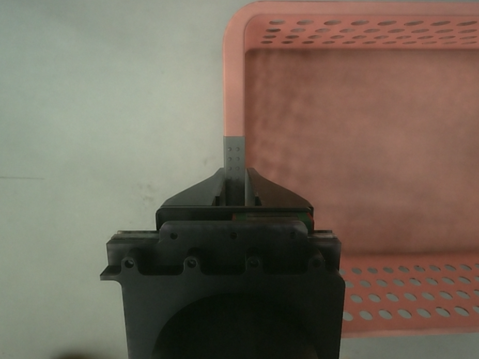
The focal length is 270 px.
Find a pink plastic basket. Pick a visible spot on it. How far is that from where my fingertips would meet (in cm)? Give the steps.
Where the fingertips would meet: at (236, 186), depth ≈ 18.5 cm
Pink plastic basket: at (420, 124), depth ≈ 23.1 cm
Ahead = object depth - fingertip depth = 23.1 - 18.5 = 4.6 cm
Right of the fingertips ≈ 16.0 cm
Down from the fingertips ≈ -5.1 cm
Straight-line distance = √(ahead² + right² + down²) = √(4.6² + 16.0² + (-5.1)²) = 17.4 cm
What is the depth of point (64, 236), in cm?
25.9
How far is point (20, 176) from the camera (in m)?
0.241
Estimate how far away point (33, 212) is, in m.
0.251
